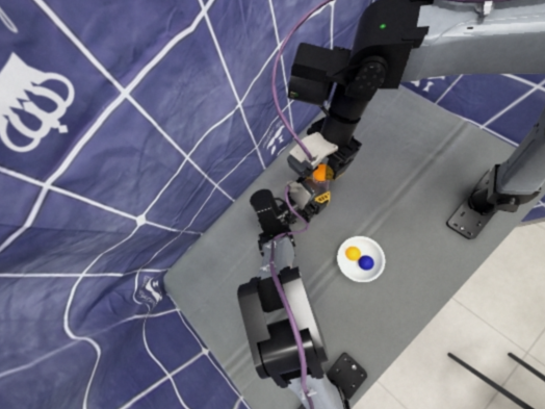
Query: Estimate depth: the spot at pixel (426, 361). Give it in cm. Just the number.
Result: 100.9
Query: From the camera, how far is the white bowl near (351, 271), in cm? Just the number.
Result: 54.1
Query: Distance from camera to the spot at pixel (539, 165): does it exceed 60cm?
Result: No.
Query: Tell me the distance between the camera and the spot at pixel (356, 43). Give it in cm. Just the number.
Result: 25.8
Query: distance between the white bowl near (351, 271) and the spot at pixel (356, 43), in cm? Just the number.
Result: 47.7
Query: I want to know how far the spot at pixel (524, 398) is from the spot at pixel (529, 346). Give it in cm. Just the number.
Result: 23.8
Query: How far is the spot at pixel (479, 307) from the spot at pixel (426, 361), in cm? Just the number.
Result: 39.9
